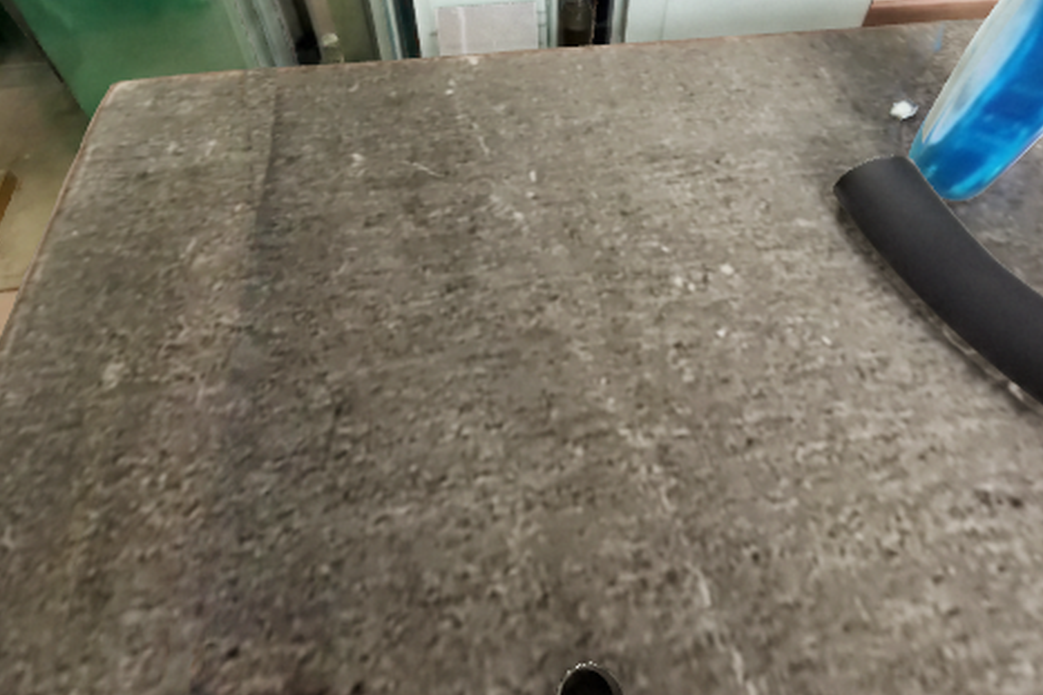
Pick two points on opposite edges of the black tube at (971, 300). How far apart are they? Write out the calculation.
Real span ≈ 3.3 cm
Opposite edges: (949, 327), (1002, 265)
Span in the image = sqrt((1002 - 949)^2 + (327 - 265)^2) = 82 px
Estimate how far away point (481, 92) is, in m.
0.344
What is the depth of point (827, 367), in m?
0.246
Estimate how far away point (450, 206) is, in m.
0.293
